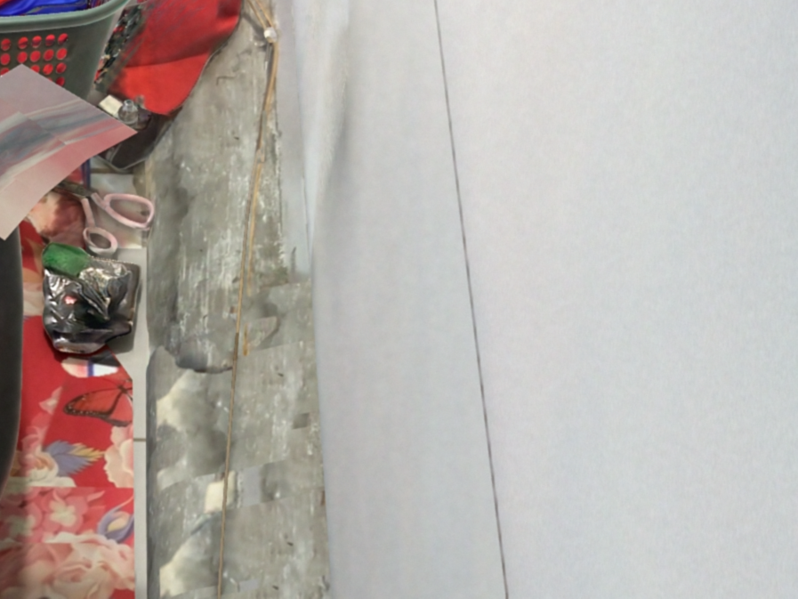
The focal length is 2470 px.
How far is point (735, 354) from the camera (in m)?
1.16
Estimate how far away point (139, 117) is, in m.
3.07
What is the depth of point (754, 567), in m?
1.12
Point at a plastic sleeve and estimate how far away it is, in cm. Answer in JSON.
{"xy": [30, 124], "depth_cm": 236.4}
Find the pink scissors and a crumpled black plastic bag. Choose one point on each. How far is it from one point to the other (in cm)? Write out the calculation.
Pink scissors: pixel (63, 186), depth ≈ 301.8 cm
Crumpled black plastic bag: pixel (84, 311), depth ≈ 289.6 cm
Difference across the image ≈ 15.4 cm
Depth difference = 301.8 - 289.6 = 12.2 cm
Distance = sqrt(difference across the image^2 + depth difference^2) = sqrt(15.4^2 + 12.2^2) = 19.6 cm
